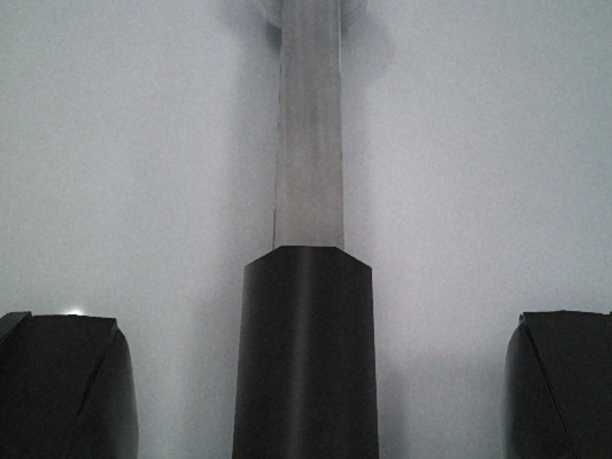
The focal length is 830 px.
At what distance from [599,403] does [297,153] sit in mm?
52

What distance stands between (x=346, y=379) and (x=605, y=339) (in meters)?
0.028

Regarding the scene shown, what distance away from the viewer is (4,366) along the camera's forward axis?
85 millimetres

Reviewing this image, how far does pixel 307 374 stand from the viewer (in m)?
0.091

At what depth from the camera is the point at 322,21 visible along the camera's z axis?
12.8 cm

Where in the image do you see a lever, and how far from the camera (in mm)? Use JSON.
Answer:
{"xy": [331, 351], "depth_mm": 93}

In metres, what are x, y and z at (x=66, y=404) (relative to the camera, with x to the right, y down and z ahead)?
(-0.023, 0.017, 0.079)

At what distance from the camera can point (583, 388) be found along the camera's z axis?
82 mm

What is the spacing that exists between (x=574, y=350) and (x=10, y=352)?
59 mm

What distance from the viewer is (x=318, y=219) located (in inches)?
4.20

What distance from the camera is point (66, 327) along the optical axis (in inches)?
3.58

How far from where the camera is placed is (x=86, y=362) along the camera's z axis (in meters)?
0.085

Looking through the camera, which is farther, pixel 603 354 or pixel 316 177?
pixel 316 177

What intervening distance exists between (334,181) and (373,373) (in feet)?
0.089

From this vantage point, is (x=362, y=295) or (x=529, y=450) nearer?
(x=529, y=450)

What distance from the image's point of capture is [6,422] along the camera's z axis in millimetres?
76

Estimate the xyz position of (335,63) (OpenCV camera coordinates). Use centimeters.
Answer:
(0.4, -2.4, 12.3)
